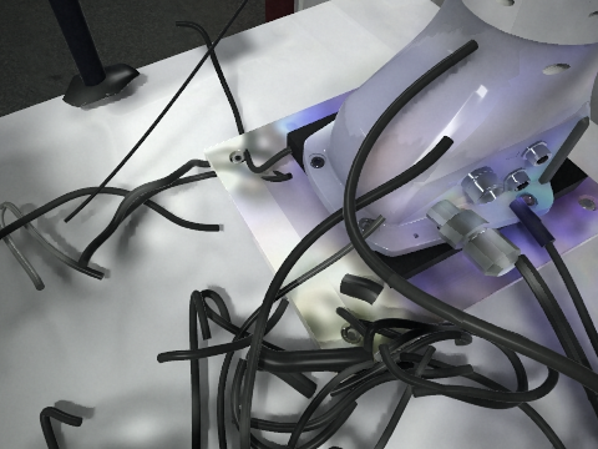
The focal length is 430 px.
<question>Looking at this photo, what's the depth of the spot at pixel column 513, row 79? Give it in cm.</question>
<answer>~29.0 cm</answer>
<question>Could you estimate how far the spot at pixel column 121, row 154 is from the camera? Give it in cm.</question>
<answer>~43.8 cm</answer>
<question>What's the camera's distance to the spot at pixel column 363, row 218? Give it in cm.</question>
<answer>~35.4 cm</answer>
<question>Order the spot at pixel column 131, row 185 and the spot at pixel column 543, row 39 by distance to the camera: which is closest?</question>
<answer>The spot at pixel column 543, row 39</answer>
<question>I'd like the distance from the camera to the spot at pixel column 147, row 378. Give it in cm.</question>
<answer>~32.1 cm</answer>
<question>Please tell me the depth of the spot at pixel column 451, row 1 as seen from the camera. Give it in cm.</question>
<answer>~30.6 cm</answer>
